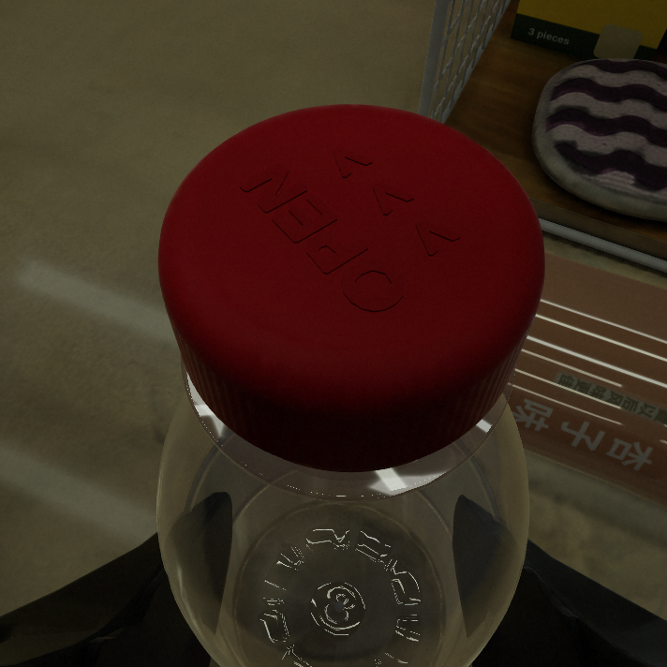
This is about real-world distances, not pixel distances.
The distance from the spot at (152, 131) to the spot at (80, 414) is 145 mm.
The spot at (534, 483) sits 219 mm from the camera.
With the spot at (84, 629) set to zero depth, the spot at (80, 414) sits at 159 mm.
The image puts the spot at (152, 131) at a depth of 304 mm.
